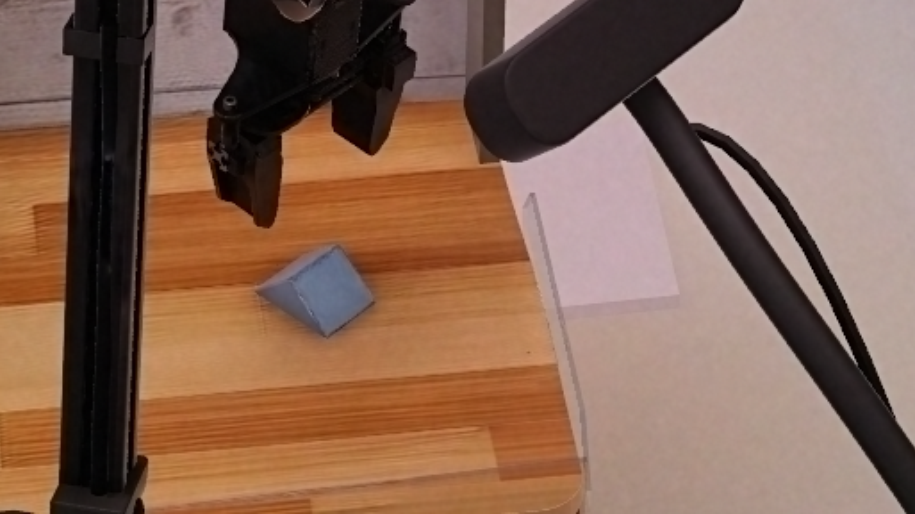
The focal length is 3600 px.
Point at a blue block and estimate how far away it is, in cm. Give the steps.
Location: (314, 300)
Endpoints: (289, 315), (354, 268)
Apparent size = √((354 - 289)² + (315 - 268)²) = 80 px
Physical size ≈ 3.2 cm
Distance = focal length · physical size / apparent size = 3600 · 3.2 / 80 = 144.0 cm
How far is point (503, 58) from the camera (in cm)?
97.3
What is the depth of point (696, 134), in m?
0.988
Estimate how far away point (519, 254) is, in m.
1.464
